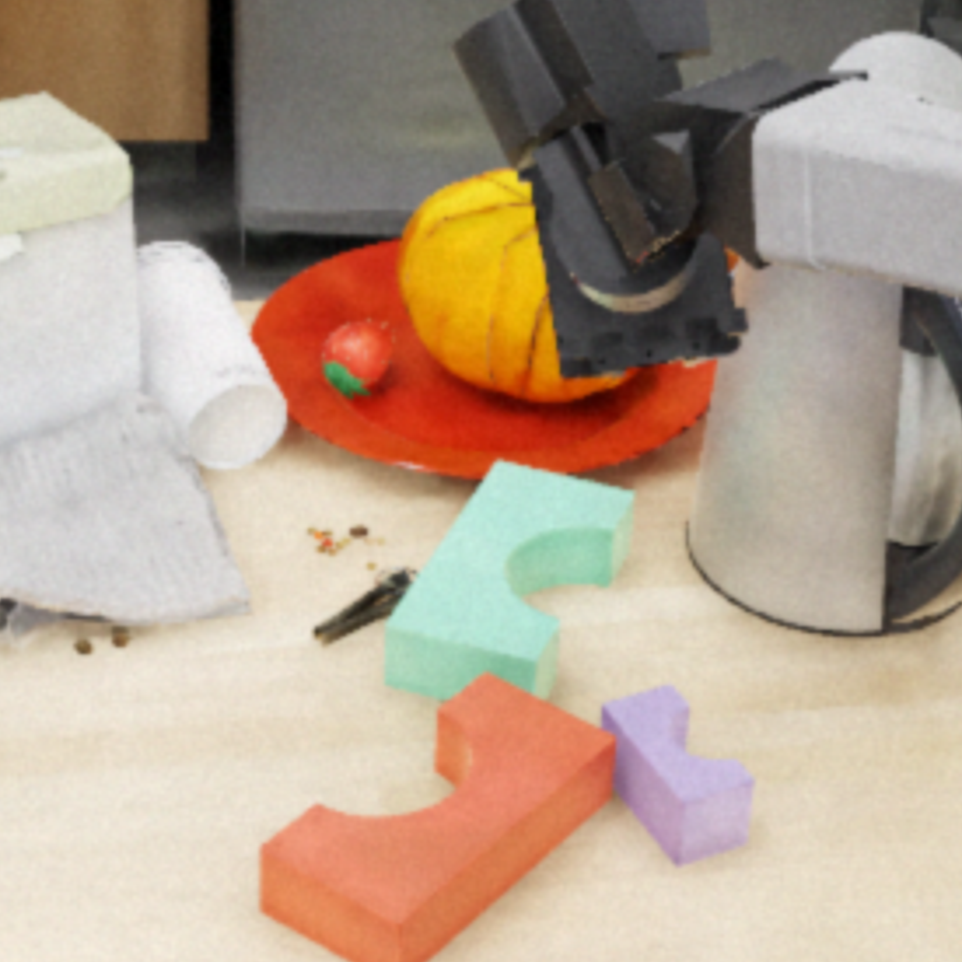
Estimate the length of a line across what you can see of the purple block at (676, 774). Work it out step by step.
Actual size ≈ 8.5 cm
Edges: (616, 699), (734, 846)
Apparent size = √((734 − 616)² + (846 − 699)²) = 189 px
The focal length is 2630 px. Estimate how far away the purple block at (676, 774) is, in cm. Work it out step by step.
Depth = focal length × actual size ÷ apparent size = 2630 × 8.5 ÷ 189 = 118.3 cm
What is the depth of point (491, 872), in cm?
109.9
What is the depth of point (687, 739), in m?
1.220
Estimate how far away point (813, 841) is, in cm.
116.9
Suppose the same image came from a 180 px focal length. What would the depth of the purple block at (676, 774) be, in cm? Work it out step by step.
Depth = focal length × actual size ÷ apparent size = 180 × 8.5 ÷ 189 = 8.1 cm
